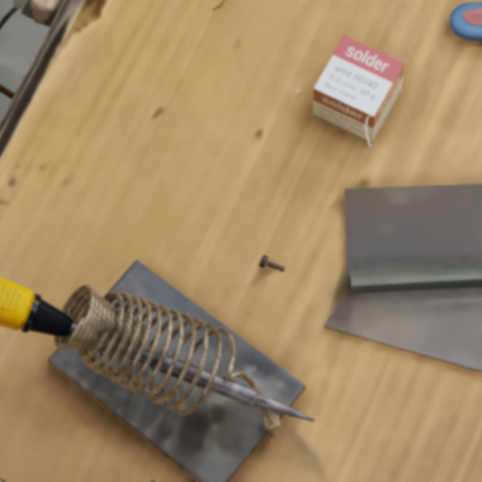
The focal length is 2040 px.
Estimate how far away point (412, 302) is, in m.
1.029
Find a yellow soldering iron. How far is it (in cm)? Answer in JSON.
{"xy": [24, 308], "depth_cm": 92.7}
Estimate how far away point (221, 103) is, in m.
1.080
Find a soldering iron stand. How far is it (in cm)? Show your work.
Position in the image: (187, 330)
Opposite edges: (127, 425), (210, 314)
Size in the image = sqrt((210 - 127)**2 + (425 - 314)**2) = 139 px
Actual size ~ 6.9 cm
Depth = focal length * actual size / size in the image = 2040 * 6.9 / 139 = 101.3 cm
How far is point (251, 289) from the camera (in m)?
1.035
